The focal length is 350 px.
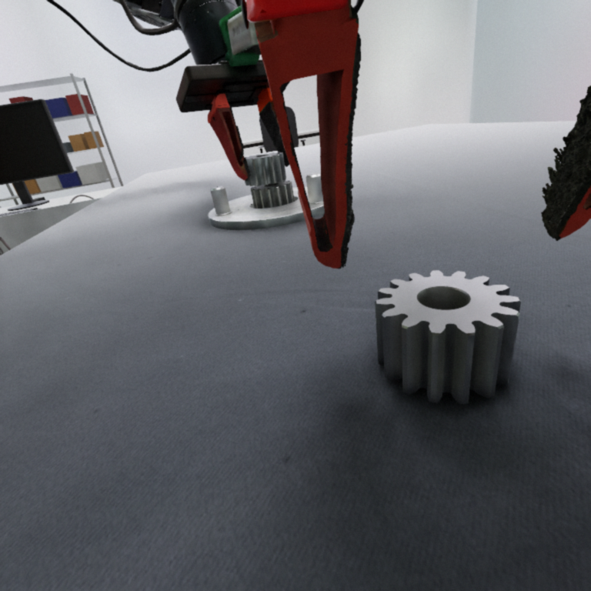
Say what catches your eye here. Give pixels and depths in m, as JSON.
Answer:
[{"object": "steel planetary gear", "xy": [270, 170], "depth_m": 0.338}, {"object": "silver carrier plate", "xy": [230, 220], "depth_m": 0.322}]

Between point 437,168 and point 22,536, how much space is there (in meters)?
0.483

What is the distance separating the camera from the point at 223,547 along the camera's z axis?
79 mm

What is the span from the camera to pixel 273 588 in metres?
0.071

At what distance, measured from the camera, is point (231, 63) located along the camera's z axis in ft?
1.016

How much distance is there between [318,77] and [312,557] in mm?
101

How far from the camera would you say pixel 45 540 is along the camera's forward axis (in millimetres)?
87

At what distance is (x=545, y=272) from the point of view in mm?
167

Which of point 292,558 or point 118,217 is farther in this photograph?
point 118,217

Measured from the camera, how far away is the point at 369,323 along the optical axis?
0.151 m

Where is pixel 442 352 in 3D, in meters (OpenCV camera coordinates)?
(0.042, 0.016, 0.100)

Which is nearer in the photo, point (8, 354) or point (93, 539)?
point (93, 539)

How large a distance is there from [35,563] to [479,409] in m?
0.119

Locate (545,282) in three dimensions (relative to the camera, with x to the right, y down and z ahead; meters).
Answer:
(0.113, -0.006, 0.159)

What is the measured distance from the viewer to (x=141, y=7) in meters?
0.529

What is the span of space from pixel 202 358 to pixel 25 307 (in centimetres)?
15.9

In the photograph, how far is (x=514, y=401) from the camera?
10.3 centimetres

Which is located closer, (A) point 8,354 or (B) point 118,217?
(A) point 8,354
